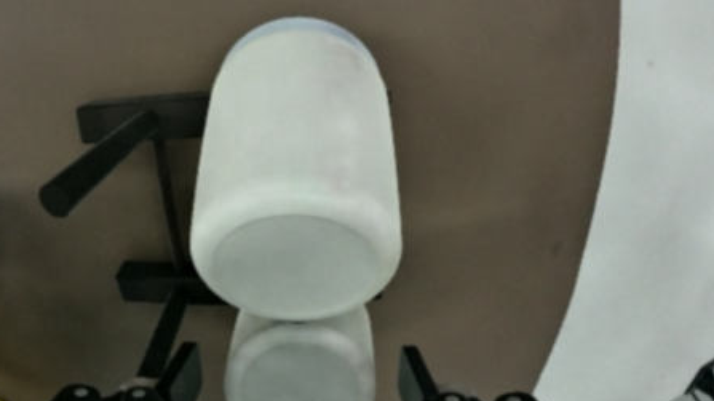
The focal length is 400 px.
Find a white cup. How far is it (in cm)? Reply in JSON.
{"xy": [294, 192], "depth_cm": 8.8}
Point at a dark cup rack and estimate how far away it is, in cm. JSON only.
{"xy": [136, 127], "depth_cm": 17.2}
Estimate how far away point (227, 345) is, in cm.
27.5
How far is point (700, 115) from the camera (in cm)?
23.0
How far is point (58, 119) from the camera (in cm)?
21.7
